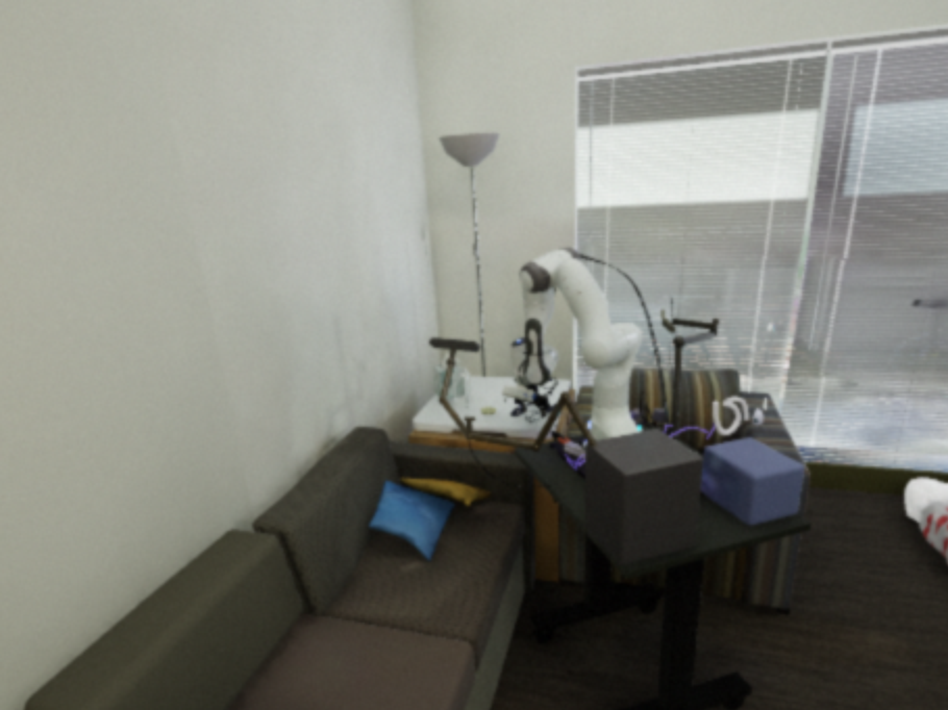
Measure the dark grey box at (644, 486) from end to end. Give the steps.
Actual size ≈ 31.9 cm
Endpoints: (644, 430), (644, 559)
Apparent size = 559 − 430 = 129 px
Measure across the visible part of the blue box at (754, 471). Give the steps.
Actual size ≈ 21.3 cm
Endpoints: (732, 513), (768, 446)
Apparent size = √((768 − 732)² + (513 − 446)²) = 76 px
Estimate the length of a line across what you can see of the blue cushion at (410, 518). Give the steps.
Actual size ≈ 24.4 cm
Endpoints: (377, 505), (441, 532)
Apparent size = √((441 − 377)² + (532 − 505)²) = 69 px
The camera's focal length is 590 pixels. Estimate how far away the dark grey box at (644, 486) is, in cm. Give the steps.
Depth = focal length × actual size / apparent size = 590 × 31.9 / 129 = 145.9 cm
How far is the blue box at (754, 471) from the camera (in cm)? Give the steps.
Depth = focal length × actual size / apparent size = 590 × 21.3 / 76 = 165.4 cm
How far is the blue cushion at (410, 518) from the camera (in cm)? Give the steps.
Depth = focal length × actual size / apparent size = 590 × 24.4 / 69 = 208.6 cm
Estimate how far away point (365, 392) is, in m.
2.559
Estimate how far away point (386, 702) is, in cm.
144.7
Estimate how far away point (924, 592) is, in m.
2.319
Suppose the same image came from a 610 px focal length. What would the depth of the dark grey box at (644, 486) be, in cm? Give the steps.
Depth = focal length × actual size / apparent size = 610 × 31.9 / 129 = 150.8 cm
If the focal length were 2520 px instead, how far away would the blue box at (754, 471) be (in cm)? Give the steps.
Depth = focal length × actual size / apparent size = 2520 × 21.3 / 76 = 706.3 cm
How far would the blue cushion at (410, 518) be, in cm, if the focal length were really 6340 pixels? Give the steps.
Depth = focal length × actual size / apparent size = 6340 × 24.4 / 69 = 2242.0 cm
